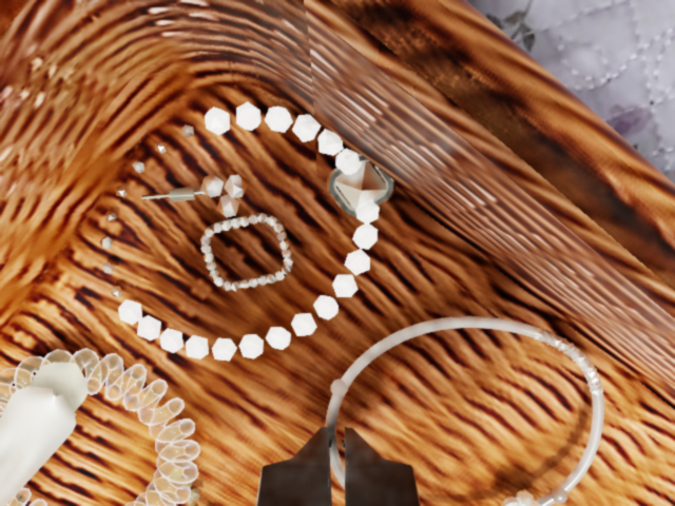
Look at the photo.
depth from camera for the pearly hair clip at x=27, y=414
6.4 in

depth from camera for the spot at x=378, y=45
4.3 in

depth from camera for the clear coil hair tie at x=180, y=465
7.6 in

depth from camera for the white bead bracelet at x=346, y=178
6.5 in

